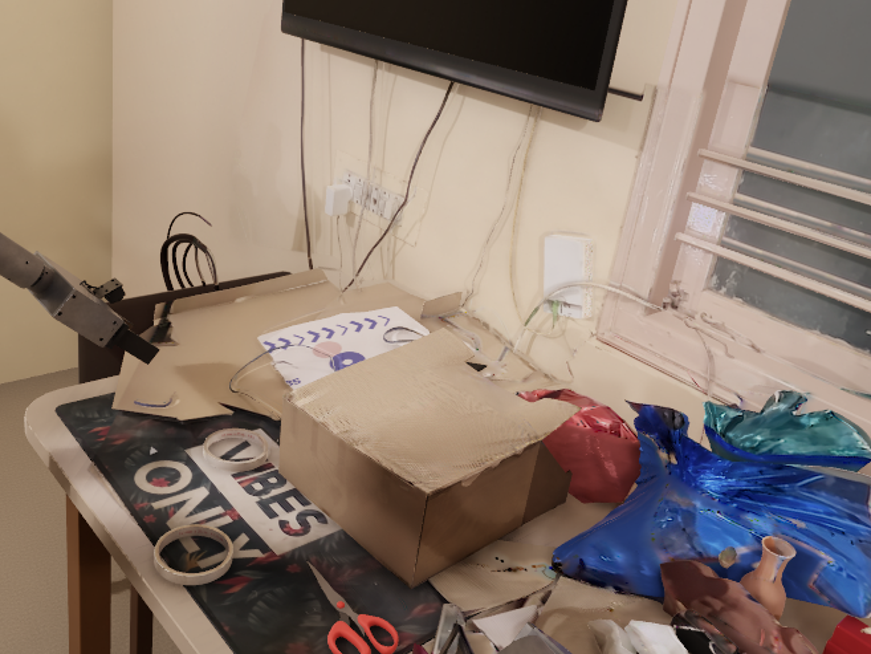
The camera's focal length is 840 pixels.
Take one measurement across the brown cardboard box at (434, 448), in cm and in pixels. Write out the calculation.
Actual span ≈ 28.3 cm
Opposite edges: (381, 354), (489, 544)
Span in pixels = √((489 - 381)² + (544 - 354)²) = 219 px
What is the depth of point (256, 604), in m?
0.876
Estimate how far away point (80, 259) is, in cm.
260.7
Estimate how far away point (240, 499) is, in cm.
103.1
